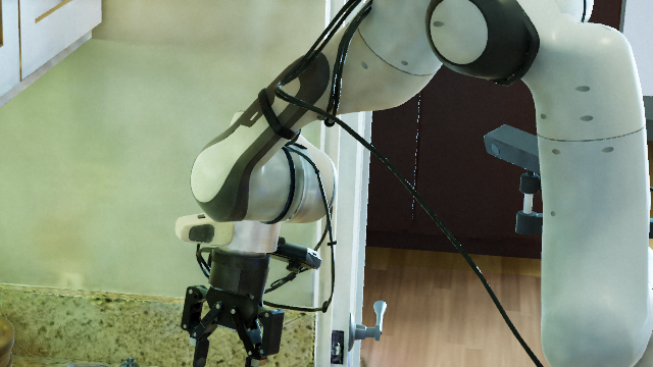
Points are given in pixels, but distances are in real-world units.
* **the spot at [305, 73] to the spot at [44, 13] straight line:** 0.34 m.
* **the spot at [257, 330] z-depth:** 1.85 m.
* **the spot at [590, 280] distance from the spot at [257, 330]:** 0.55 m.
* **nearest to cam (the spot at [44, 13]|the spot at [590, 280]):** The spot at [590, 280].
